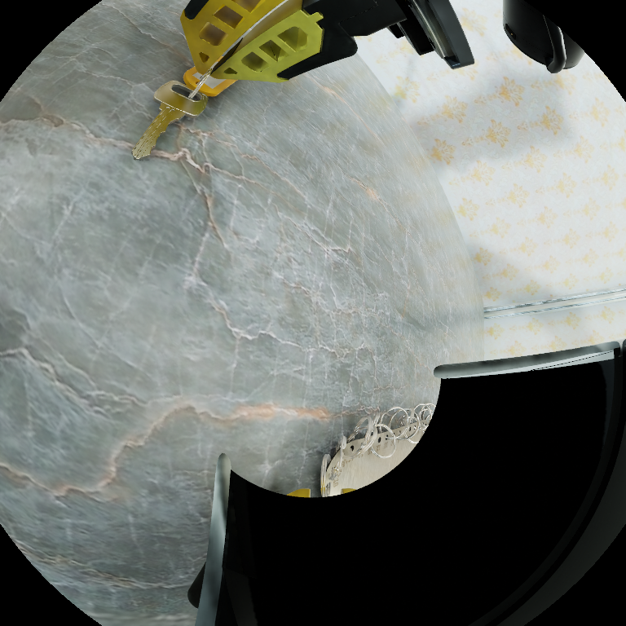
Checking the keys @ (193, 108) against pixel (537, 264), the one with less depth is the keys @ (193, 108).
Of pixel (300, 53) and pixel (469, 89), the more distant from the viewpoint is pixel (469, 89).
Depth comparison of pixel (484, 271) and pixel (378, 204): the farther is pixel (484, 271).
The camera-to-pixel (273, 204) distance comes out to 114 millimetres.
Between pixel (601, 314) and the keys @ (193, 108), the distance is 897 millimetres.
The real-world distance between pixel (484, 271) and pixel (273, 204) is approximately 659 millimetres.
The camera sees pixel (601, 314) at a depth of 391 millimetres.
